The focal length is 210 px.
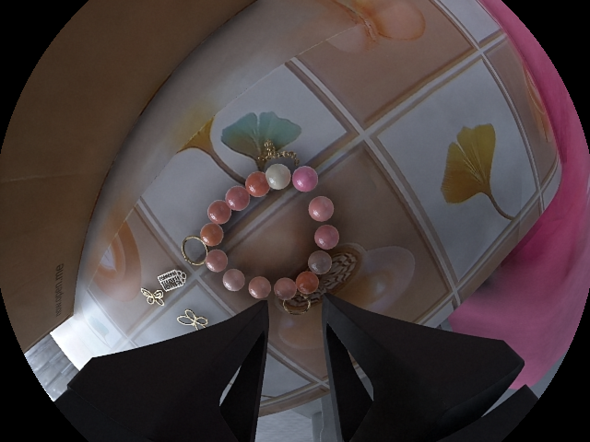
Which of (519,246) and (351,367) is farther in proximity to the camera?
(519,246)

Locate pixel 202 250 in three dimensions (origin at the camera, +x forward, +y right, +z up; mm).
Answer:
(89, -43, -14)

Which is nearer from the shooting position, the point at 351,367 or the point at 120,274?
the point at 351,367

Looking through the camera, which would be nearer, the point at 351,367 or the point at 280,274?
the point at 351,367

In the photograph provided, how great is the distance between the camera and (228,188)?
0.084m

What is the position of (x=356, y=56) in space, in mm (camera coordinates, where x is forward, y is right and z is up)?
(71, 28, 75)

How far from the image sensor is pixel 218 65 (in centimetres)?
7.2

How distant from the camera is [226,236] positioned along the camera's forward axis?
0.088 meters

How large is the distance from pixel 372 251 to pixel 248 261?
0.056 m

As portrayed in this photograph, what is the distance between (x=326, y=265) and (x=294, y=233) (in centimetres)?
1.9

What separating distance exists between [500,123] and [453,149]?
4.4cm

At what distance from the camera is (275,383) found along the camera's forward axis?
0.106 meters

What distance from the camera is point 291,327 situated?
9.6cm

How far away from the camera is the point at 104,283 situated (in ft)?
0.312

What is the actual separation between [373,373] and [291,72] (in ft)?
0.339

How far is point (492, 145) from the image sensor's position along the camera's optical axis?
0.073 meters

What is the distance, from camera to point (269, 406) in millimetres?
113
